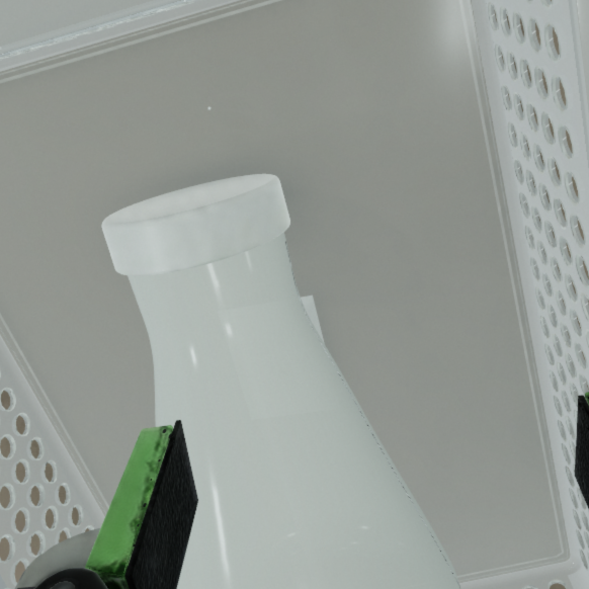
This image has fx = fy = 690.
Q1. i need the depth for pixel (48, 554)
A1. 12.6 centimetres

Q2. Estimate depth: pixel (175, 192).
A2. 22.0 centimetres

Q3. What depth would a depth sensor at the camera report for pixel (550, 358)?
A3. 24.6 centimetres

Q4. Does pixel (564, 401) appear deeper in the image than pixel (234, 194)? (Y/N)
A4. Y

Q5. In this photo, does pixel (132, 230) lie less than 8 centimetres from the point the shot was taken from? (Y/N)
A5. N

Q6. How far is pixel (550, 358) located from pixel (48, 554)?
A6. 18.3 centimetres

